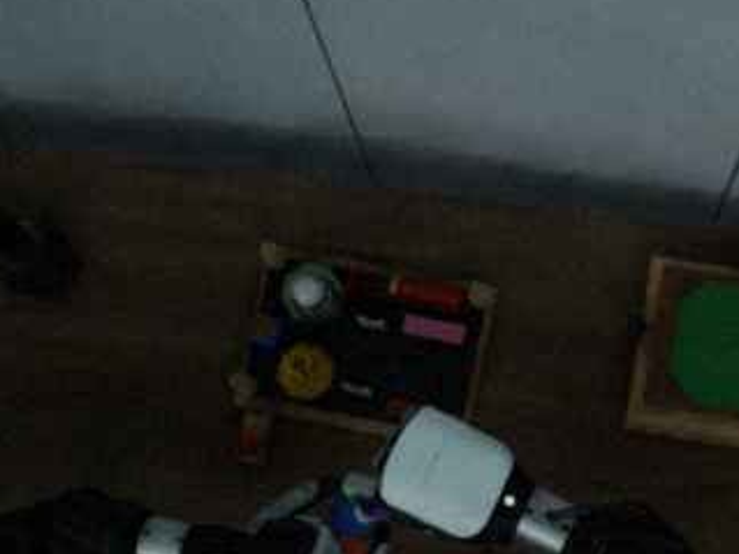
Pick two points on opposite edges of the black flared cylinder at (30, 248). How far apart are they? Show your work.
Physical span ≈ 7.6 cm
Edge pixels: (0, 279), (54, 224)
Apparent span = √((54 - 0)² + (279 - 224)²) = 77 px
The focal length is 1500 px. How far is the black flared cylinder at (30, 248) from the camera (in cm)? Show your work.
Depth = focal length · physical span / apparent span = 1500 · 7.6 / 77 = 148.1 cm
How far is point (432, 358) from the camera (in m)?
1.488
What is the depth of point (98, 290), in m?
1.535
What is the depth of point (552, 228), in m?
1.512
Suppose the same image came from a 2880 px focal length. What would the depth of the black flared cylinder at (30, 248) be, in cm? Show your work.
Depth = focal length · physical span / apparent span = 2880 · 7.6 / 77 = 284.3 cm
